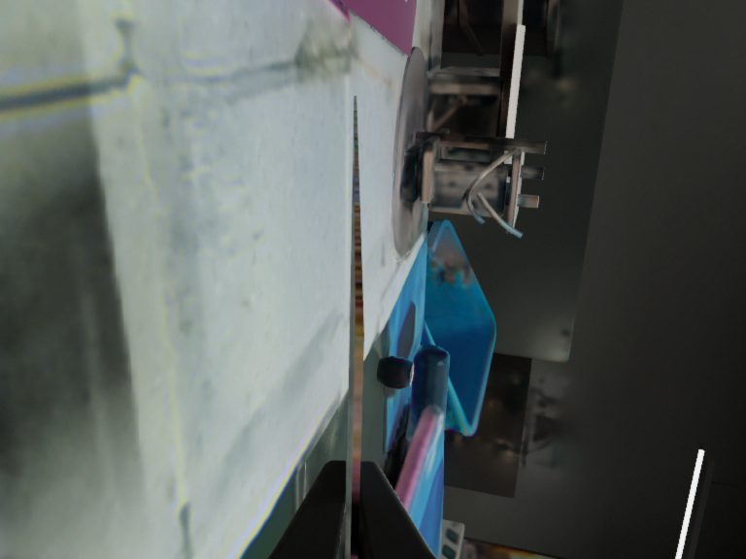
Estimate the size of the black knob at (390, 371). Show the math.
Real span ~ 5.3 cm
Opposite edges: (376, 369), (412, 375)
Span in pixels = sqrt((412 - 376)**2 + (375 - 369)**2) = 36 px
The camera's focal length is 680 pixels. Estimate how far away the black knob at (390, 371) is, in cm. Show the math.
Depth = focal length * real span / span in pixels = 680 * 5.3 / 36 = 100.1 cm
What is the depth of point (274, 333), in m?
0.51
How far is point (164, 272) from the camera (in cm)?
34.4
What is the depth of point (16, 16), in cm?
23.2
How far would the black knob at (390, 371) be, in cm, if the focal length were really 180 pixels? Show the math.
Depth = focal length * real span / span in pixels = 180 * 5.3 / 36 = 26.5 cm
